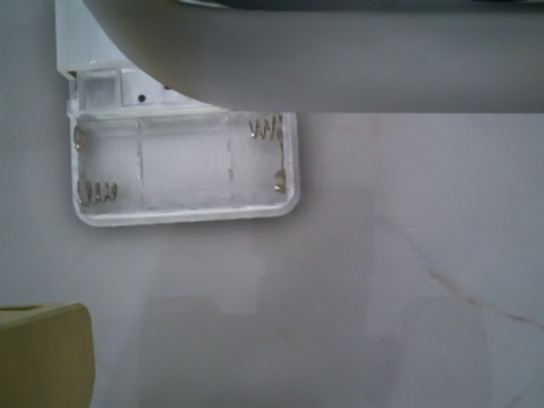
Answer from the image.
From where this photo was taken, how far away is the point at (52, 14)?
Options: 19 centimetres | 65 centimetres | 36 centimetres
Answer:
19 centimetres
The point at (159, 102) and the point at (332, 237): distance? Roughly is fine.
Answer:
5 centimetres
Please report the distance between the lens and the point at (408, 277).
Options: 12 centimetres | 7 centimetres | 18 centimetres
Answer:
18 centimetres
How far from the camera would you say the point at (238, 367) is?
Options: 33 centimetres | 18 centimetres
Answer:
18 centimetres
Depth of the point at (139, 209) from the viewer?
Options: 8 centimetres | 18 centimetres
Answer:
18 centimetres
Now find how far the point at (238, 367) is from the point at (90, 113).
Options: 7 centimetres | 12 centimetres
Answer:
7 centimetres
